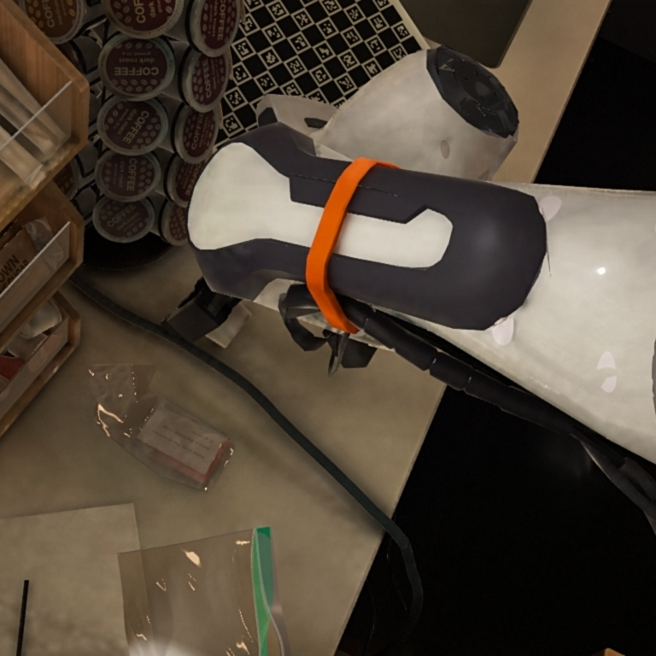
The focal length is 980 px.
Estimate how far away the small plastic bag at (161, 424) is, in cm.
78.5
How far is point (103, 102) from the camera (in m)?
0.690
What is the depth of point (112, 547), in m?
0.753
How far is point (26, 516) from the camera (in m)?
0.753
